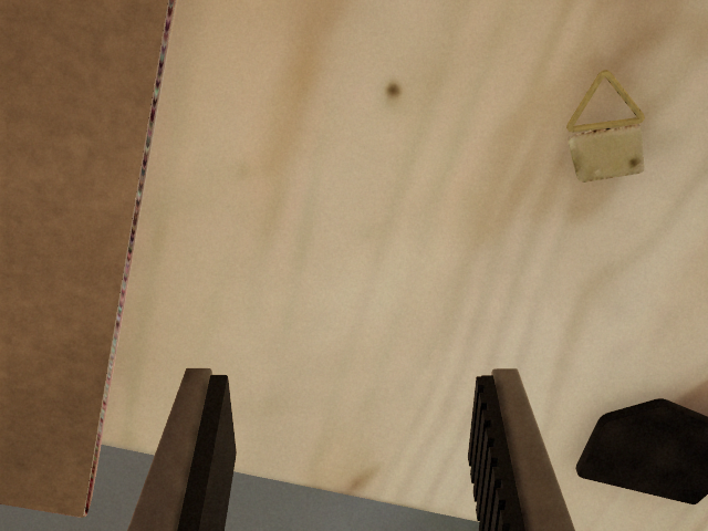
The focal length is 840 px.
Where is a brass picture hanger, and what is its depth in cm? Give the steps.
Pixel: (602, 159)
Edges: (567, 130), (644, 118)
Size in the image = sqrt((644 - 567)**2 + (130 - 118)**2) = 78 px
True size ~ 1.8 cm
Distance from the camera = focal length * true size / size in the image = 840 * 1.8 / 78 = 19.4 cm
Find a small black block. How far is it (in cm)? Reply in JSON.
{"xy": [624, 448], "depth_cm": 25.1}
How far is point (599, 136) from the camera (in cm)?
19.6
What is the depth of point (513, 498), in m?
0.125
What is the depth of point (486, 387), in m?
0.145
